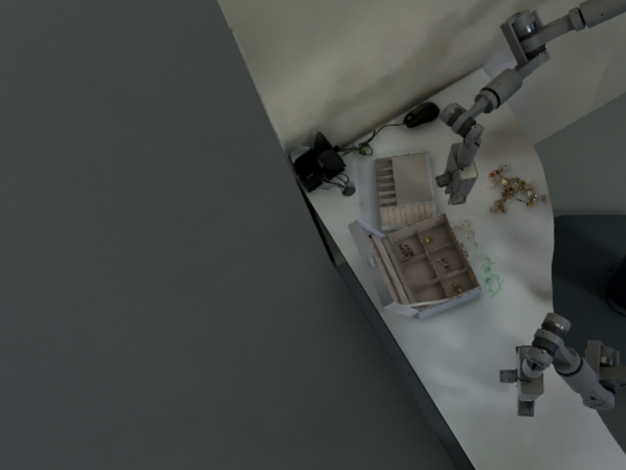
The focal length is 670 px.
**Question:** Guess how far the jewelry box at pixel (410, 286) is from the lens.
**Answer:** About 1.76 m.

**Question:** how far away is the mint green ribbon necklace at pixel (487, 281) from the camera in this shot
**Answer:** About 1.73 m from the camera.

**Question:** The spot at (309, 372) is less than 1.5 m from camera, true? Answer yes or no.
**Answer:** no

